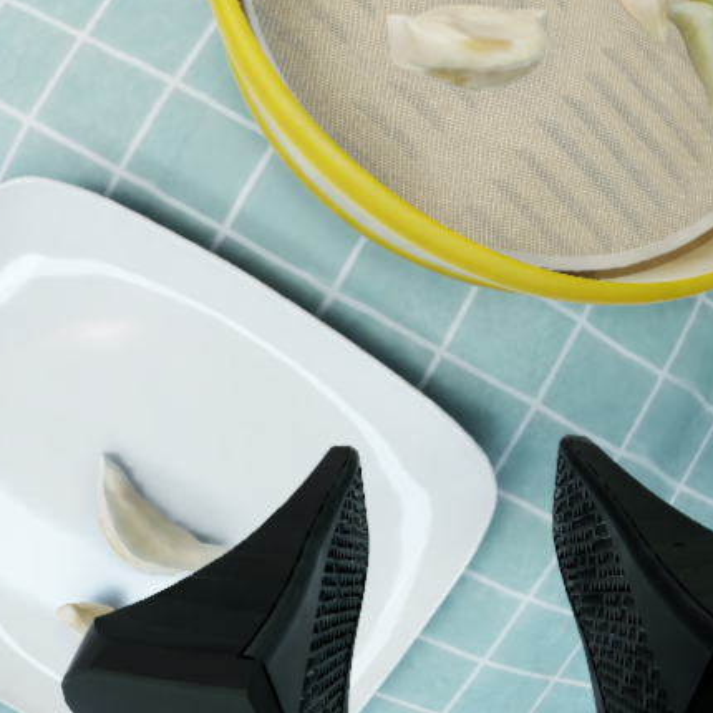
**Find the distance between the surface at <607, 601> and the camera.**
Roughly 7.9 cm.

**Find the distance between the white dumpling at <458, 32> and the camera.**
Roughly 16.1 cm.

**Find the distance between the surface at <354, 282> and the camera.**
Roughly 22.1 cm.

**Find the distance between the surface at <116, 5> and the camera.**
Roughly 19.6 cm.

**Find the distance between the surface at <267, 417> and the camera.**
Roughly 22.1 cm.

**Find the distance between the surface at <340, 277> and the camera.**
Roughly 22.0 cm.

